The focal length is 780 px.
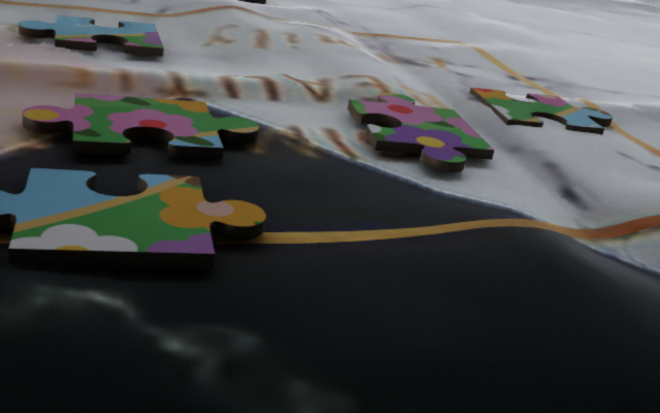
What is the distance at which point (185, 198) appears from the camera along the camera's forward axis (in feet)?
0.45

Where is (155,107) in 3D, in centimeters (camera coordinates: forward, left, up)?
(17.9, 4.0, 2.3)

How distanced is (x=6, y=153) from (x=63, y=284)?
0.05 m

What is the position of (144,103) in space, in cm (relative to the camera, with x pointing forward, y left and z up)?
(18.1, 4.3, 2.4)

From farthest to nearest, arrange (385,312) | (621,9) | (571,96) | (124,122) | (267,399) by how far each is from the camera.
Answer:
(621,9) > (571,96) > (124,122) > (385,312) > (267,399)

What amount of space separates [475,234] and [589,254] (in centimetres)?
2.3

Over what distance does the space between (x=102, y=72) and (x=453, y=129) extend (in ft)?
0.30

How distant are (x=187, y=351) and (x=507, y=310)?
5.1 cm

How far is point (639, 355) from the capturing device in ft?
0.37

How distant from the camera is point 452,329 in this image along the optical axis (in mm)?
115

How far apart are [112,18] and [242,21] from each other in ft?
0.14

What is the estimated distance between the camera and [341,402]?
97 mm

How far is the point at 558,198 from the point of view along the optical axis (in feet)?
0.58

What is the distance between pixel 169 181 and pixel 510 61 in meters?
0.19

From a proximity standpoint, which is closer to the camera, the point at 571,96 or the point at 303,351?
the point at 303,351

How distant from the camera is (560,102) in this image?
0.795 feet

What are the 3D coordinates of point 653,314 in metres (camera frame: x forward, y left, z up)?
(0.125, -0.052, -0.017)

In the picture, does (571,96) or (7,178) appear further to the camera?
(571,96)

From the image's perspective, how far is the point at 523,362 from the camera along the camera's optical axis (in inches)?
4.33

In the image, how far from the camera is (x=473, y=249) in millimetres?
140

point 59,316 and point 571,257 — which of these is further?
point 571,257

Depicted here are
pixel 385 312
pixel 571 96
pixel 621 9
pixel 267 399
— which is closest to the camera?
pixel 267 399

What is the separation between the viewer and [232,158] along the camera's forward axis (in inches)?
6.61
